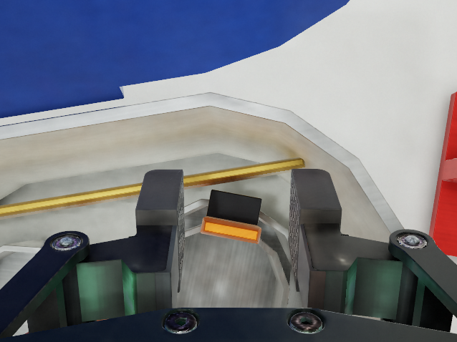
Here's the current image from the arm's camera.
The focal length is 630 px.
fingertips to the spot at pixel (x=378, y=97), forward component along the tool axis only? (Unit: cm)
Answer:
Still 12.5 cm.
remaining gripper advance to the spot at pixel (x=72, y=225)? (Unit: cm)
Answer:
I'd say 9.7 cm.
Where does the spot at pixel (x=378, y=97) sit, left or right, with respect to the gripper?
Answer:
For the spot at pixel (x=378, y=97), it's right.
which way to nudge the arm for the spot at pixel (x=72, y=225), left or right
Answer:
Should be left.
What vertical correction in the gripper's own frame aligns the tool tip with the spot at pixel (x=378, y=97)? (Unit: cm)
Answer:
Move 1.6 cm down.
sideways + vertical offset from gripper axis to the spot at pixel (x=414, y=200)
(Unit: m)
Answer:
It's 0.073 m to the right and 0.052 m down.
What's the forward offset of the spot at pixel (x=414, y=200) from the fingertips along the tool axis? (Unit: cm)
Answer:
10.5 cm from the fingertips.
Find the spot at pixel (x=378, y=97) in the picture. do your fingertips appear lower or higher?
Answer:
The fingertips are lower in the picture.
